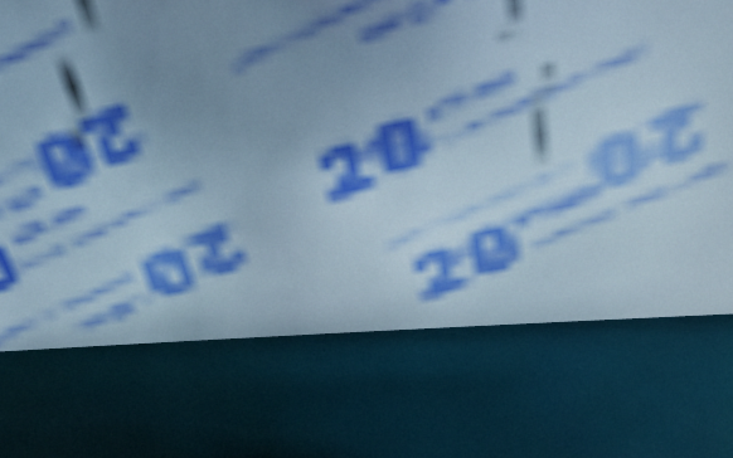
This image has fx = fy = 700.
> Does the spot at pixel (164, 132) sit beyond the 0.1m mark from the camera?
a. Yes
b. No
b. No
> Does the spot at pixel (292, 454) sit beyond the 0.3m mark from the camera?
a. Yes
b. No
b. No
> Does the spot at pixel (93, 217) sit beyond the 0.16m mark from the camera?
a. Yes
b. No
b. No
